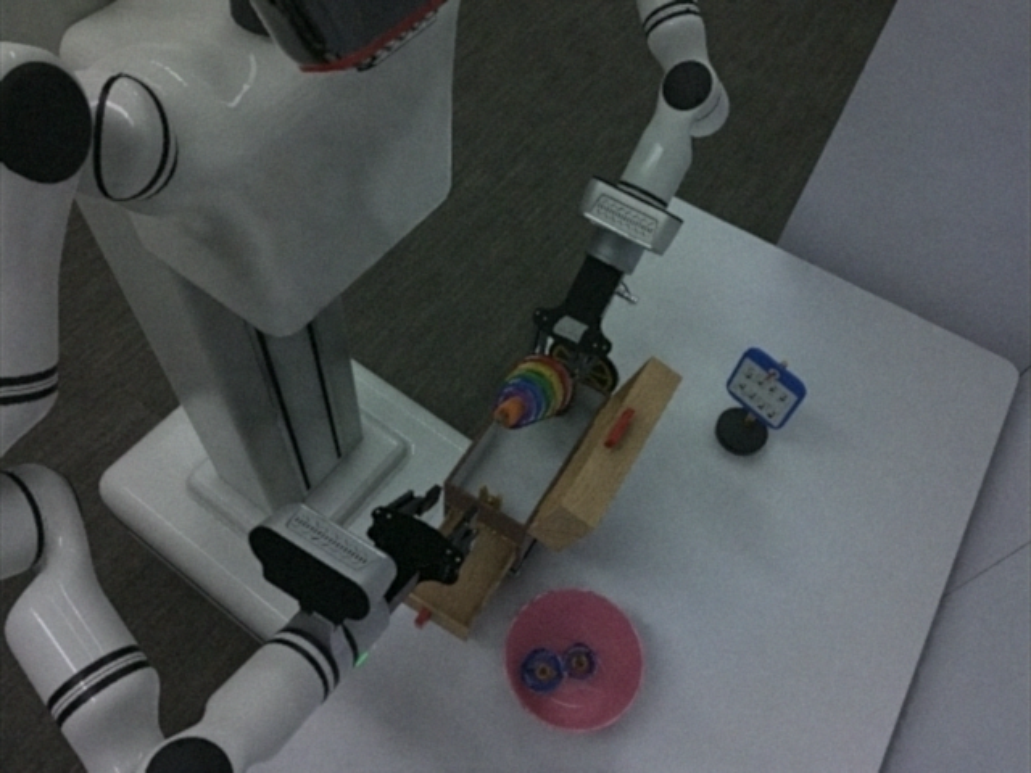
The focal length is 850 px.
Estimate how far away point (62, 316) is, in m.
2.042
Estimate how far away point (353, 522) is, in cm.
148.0
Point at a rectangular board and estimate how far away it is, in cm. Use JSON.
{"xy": [751, 372], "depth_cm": 102.6}
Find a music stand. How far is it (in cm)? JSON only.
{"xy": [728, 432], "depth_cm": 112.0}
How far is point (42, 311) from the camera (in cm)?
50.0
